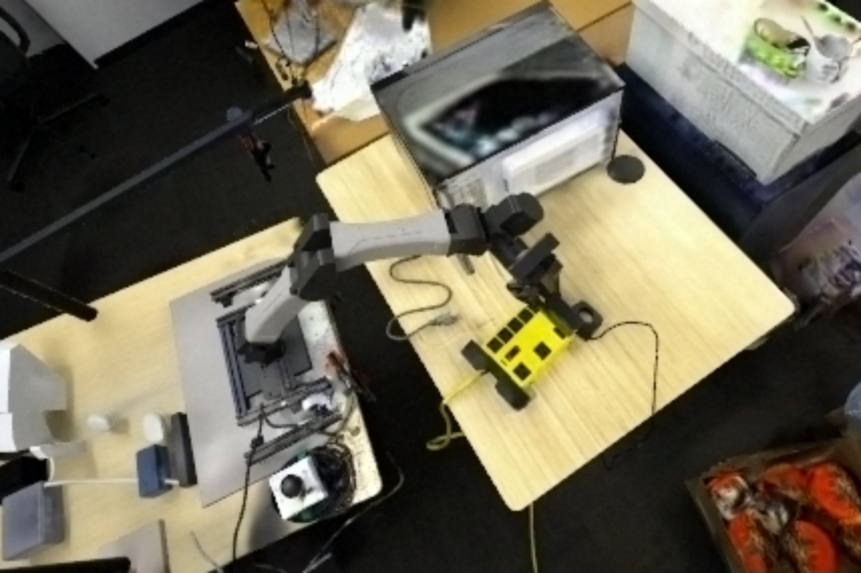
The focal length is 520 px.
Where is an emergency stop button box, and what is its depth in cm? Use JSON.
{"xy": [300, 477], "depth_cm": 90.0}
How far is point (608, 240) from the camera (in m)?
1.139
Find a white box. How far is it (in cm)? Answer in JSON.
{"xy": [769, 149], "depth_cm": 115.6}
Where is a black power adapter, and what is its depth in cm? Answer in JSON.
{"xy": [570, 326], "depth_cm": 91.4}
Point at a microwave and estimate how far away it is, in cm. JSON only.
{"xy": [513, 131], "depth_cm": 97.8}
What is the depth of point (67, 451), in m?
1.027
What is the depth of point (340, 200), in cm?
127.1
